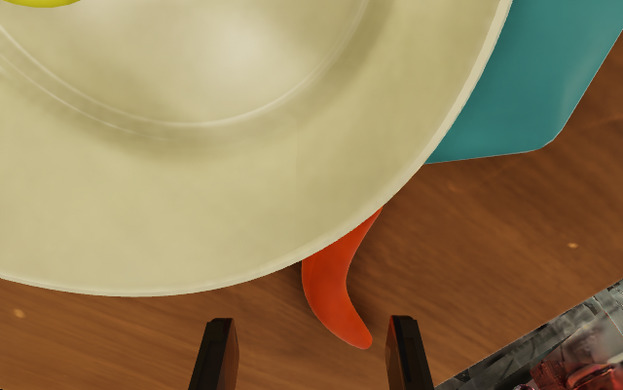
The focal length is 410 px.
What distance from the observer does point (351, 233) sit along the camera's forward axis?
123 millimetres

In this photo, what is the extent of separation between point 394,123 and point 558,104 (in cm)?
2.5

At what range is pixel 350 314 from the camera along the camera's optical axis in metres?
0.155

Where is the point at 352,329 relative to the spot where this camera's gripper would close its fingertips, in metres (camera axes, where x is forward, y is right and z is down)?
(0.030, 0.016, 0.010)

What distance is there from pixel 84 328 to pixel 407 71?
0.574 feet

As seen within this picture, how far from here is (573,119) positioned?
12.1 cm

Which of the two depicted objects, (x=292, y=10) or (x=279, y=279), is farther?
(x=279, y=279)

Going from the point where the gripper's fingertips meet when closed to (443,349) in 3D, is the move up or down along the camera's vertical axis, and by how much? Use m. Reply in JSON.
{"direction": "down", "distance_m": 0.028}

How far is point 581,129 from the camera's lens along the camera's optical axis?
123mm

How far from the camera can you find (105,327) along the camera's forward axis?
0.588 feet

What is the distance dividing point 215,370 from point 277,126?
6.6 centimetres

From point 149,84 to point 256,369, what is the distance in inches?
5.56

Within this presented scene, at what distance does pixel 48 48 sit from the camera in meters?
0.108

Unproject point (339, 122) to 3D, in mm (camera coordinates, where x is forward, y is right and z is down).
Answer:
(97, 6, -17)

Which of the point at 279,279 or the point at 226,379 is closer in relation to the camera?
the point at 226,379

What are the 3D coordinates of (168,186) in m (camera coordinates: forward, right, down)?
(0.107, -0.037, -0.002)

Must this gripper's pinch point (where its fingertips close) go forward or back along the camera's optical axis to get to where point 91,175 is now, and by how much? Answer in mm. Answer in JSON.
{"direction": "back", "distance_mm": 24}

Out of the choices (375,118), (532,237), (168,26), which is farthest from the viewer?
(532,237)

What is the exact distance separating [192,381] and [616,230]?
147 millimetres

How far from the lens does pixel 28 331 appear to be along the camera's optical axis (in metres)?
0.181

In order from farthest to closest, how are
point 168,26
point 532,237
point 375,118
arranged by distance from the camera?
point 532,237
point 168,26
point 375,118

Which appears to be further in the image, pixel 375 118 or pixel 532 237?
pixel 532 237

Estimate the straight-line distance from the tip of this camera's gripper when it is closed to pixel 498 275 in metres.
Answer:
0.078

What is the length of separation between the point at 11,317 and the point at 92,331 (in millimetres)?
33

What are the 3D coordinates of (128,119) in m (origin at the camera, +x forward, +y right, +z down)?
(0.119, -0.052, -0.022)

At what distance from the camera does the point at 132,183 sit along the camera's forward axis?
0.350 ft

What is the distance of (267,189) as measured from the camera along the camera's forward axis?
97 mm
